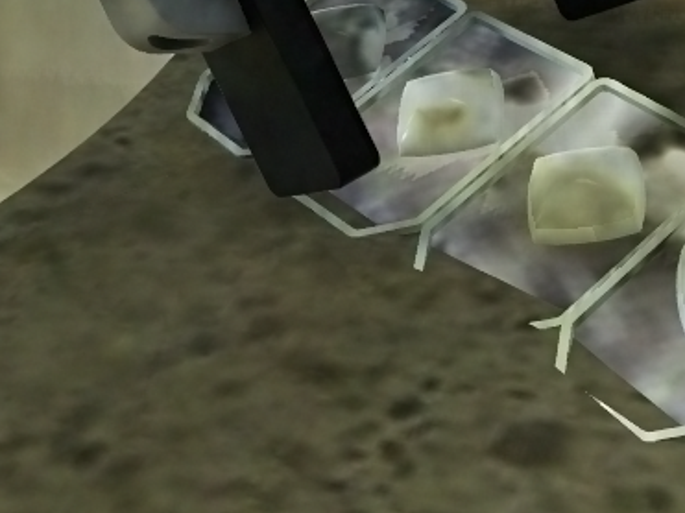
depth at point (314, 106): 21 centimeters.
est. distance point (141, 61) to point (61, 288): 23 centimeters.
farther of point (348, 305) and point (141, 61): Point (141, 61).
